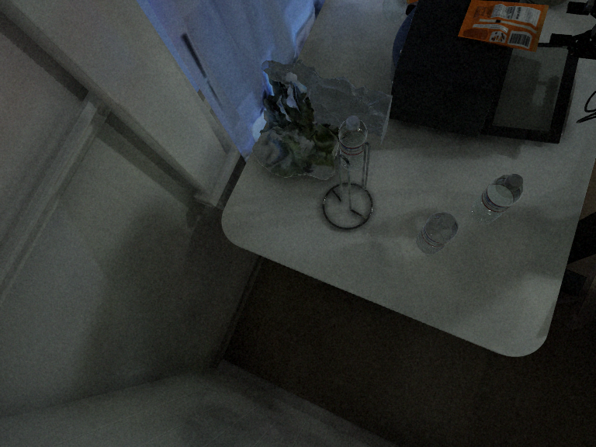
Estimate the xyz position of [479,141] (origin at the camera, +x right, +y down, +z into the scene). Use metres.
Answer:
(0.452, -0.204, 0.955)

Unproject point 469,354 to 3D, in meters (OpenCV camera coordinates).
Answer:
(0.674, 0.513, 1.501)

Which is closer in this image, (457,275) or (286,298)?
(457,275)

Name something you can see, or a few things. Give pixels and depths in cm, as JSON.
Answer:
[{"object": "orange snack bag", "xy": [486, 18], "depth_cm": 79.5}, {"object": "bagged leafy greens", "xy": [298, 129], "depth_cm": 93.4}, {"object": "grey metal wire holder", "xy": [337, 185], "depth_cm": 96.3}, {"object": "water bottle", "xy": [492, 208], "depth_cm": 79.7}]

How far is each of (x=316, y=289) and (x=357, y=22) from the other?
102.8cm

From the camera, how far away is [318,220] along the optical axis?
3.143ft

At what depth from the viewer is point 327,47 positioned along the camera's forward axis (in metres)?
1.09

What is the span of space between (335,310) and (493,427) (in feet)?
2.34

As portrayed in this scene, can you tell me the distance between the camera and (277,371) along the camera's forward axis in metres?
1.58

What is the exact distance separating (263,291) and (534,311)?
1.08 meters

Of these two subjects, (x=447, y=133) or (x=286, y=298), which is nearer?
(x=447, y=133)

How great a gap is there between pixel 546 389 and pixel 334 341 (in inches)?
31.66

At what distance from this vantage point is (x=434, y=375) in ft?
4.91

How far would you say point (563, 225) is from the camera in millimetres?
874

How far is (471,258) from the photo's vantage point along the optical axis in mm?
882

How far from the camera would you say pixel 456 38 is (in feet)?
2.66

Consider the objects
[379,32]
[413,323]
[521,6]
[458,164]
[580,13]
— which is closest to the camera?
[580,13]

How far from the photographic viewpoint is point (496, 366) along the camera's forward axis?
147.7 cm
